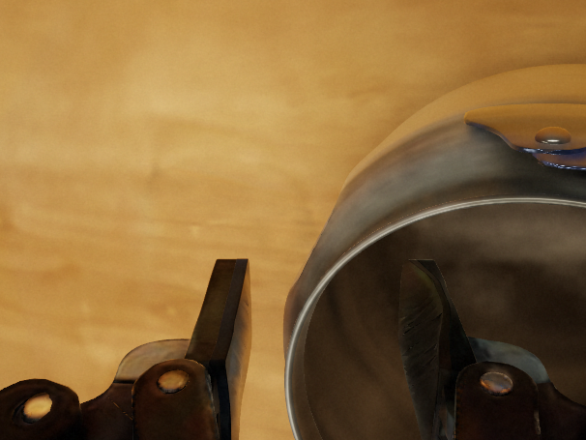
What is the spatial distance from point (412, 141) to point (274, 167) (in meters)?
0.082

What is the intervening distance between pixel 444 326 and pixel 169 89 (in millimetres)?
125

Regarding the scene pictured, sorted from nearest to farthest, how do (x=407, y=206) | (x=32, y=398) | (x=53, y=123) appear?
1. (x=32, y=398)
2. (x=407, y=206)
3. (x=53, y=123)

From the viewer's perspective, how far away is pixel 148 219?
0.236 meters

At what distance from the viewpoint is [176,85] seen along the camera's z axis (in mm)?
210

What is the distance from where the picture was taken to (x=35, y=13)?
21.9cm

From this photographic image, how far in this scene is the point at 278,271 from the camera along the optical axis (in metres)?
0.224

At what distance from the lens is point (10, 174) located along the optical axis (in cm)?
25.1

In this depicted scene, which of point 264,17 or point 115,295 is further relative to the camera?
point 115,295

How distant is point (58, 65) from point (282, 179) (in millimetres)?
82

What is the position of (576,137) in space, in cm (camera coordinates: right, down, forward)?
(4.4, -1.3, 10.9)

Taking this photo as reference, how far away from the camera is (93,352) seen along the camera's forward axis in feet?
0.899

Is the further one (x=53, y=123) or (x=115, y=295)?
(x=115, y=295)

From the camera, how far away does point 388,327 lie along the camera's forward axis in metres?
0.212

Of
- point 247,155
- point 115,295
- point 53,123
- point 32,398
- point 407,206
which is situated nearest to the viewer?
point 32,398

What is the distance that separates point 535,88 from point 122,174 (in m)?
0.143

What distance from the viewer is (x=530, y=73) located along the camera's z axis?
0.499ft

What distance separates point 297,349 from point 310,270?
1.6 cm

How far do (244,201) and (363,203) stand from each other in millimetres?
90

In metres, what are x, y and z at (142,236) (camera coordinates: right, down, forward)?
(-0.052, 0.006, 0.240)

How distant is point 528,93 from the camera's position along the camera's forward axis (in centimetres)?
13.0

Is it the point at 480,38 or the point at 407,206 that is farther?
the point at 480,38

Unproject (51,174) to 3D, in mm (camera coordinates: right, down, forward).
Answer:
(-84, -16, 244)
